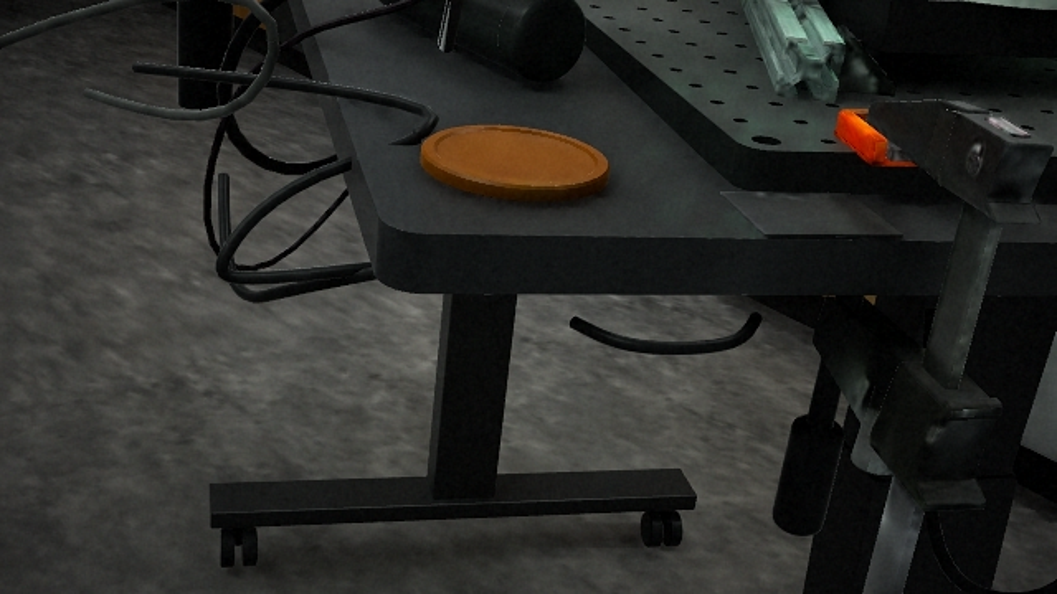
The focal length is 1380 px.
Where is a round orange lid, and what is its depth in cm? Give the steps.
Location: (509, 159)
Edges: (421, 163), (607, 163)
Apparent size = 607 - 421 = 186 px
True size ≈ 6.8 cm
Depth = focal length * true size / apparent size = 1380 * 6.8 / 186 = 50.5 cm
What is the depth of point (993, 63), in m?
0.679
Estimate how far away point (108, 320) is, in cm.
232.0
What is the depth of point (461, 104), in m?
0.573
